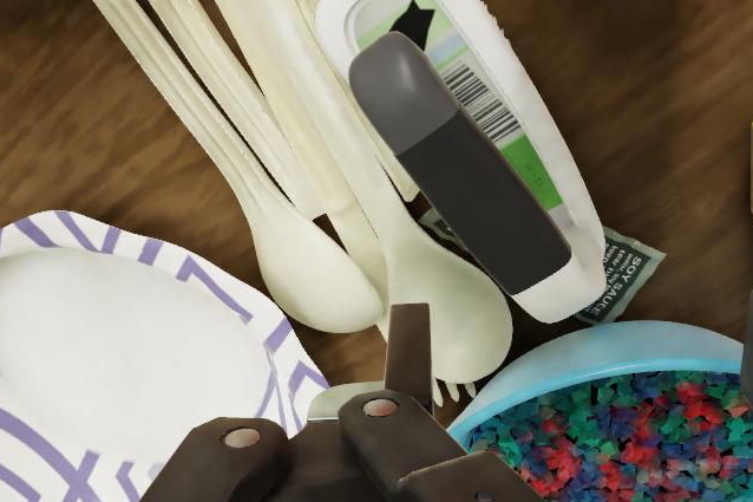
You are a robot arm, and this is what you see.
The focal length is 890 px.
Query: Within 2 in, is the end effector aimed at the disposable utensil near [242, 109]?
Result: No.
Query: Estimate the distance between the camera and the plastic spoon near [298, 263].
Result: Approximately 11 in.
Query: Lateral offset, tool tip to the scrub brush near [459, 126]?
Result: Left: 1 in.
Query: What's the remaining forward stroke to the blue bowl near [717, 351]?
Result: Approximately 2 in.
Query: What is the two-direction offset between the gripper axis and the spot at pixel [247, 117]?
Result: Left: 3 in, up: 1 in.
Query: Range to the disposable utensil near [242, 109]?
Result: Approximately 10 in.
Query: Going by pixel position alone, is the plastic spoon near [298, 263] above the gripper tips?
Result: Yes.
